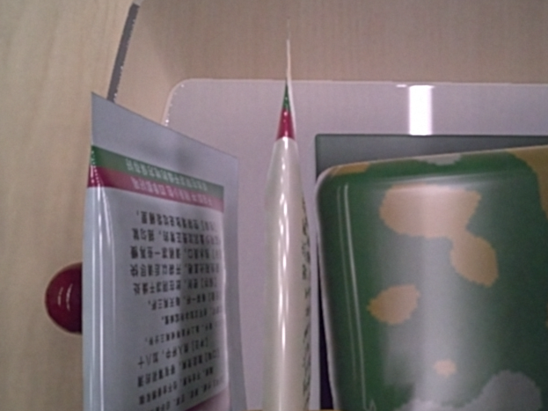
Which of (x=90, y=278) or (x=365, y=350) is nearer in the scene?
(x=90, y=278)

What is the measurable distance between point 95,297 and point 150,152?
0.03 metres

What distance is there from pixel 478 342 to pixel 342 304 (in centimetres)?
3.0

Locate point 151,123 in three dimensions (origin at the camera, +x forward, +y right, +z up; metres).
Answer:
(0.125, -0.025, 0.017)

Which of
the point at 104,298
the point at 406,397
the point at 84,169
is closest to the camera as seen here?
the point at 104,298

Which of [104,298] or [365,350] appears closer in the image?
[104,298]

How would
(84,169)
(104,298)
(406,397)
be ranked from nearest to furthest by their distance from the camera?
(104,298) → (406,397) → (84,169)

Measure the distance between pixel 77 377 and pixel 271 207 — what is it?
0.13 metres

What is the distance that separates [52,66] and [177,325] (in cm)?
11.3

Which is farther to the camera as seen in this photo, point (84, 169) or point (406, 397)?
point (84, 169)

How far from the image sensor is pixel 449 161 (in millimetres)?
135

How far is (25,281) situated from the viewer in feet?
0.62

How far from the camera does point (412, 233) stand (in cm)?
13.0

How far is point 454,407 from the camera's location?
12.6 cm

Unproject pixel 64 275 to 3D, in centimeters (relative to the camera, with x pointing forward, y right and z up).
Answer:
(12.9, -4.4, -1.5)

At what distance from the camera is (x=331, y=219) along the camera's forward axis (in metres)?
0.13

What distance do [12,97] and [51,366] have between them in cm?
8.5

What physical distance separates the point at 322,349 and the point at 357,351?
0.02m

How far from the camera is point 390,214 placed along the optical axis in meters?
0.13

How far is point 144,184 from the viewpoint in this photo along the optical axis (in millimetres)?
118

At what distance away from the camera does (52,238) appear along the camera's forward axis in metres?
0.19

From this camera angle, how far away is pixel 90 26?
0.20m

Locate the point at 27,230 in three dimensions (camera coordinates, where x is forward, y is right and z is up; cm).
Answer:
(19.1, -7.6, -0.8)
